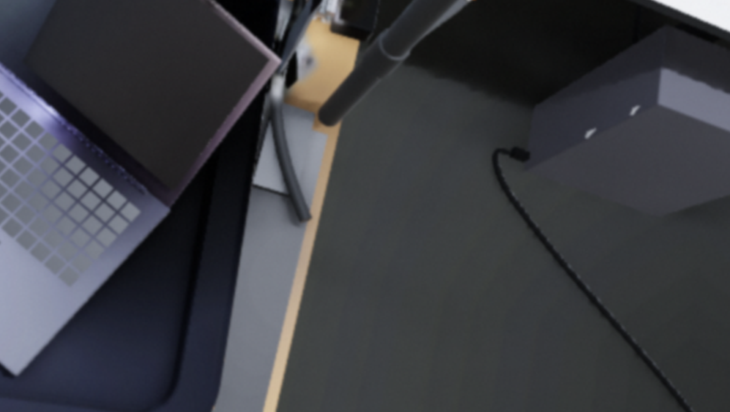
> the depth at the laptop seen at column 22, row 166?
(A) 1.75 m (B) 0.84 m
B
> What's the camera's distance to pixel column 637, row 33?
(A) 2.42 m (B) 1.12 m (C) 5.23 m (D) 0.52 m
A
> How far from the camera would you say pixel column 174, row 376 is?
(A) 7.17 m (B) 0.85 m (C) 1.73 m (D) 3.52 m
B
